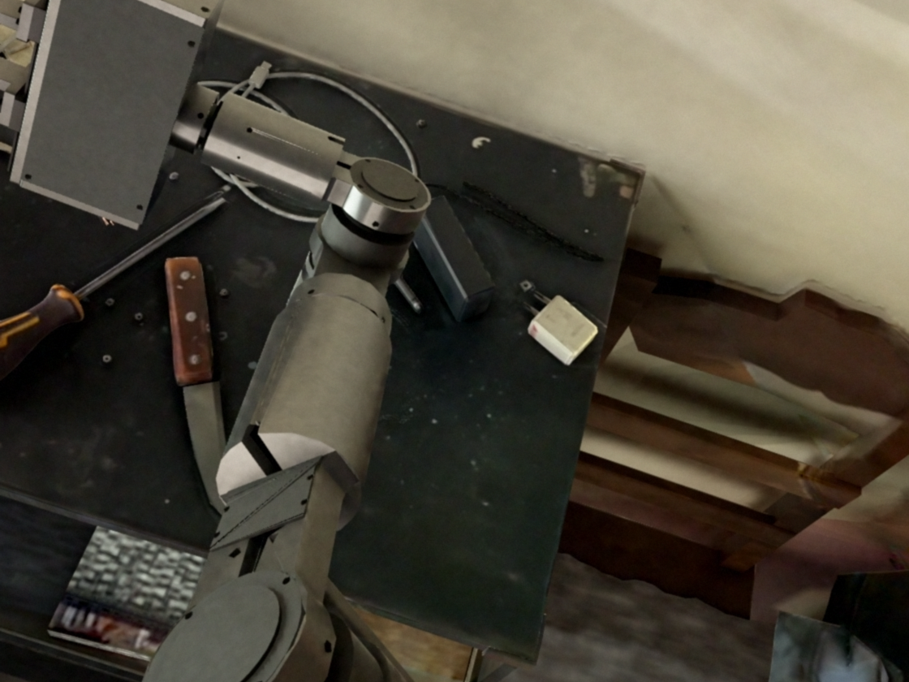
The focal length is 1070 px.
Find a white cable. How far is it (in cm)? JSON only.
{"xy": [264, 69], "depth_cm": 92.4}
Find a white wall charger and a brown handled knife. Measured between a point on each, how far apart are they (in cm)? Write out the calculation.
White wall charger: at (563, 327), depth ≈ 84.9 cm
Brown handled knife: at (193, 367), depth ≈ 77.2 cm
Difference across the image ≈ 27.0 cm
Depth difference = 84.9 − 77.2 = 7.7 cm
Total distance = √(difference across the image² + depth difference²) = √(27.0² + 7.7²) = 28.1 cm
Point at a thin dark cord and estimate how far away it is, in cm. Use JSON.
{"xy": [596, 256], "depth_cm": 91.2}
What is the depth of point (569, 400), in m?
0.84
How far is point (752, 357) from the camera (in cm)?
112.6
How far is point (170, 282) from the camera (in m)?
0.80
